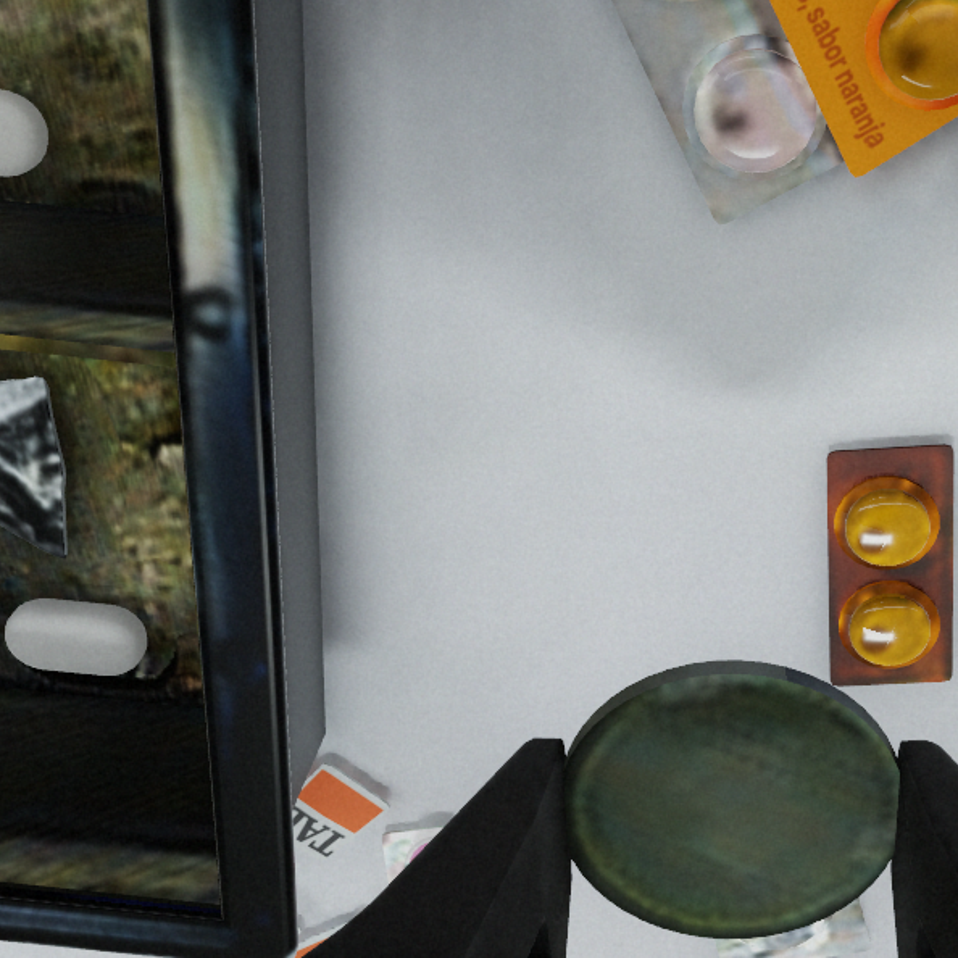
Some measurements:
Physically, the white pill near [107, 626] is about 1.6 cm in length.
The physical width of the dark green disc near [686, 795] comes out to 2.7 cm.
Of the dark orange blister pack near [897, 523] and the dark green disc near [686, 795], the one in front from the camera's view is the dark green disc.
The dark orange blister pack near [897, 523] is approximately 1.4 cm in width.
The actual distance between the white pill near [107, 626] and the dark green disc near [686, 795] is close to 8.4 cm.
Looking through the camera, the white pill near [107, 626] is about 16.1 cm away.
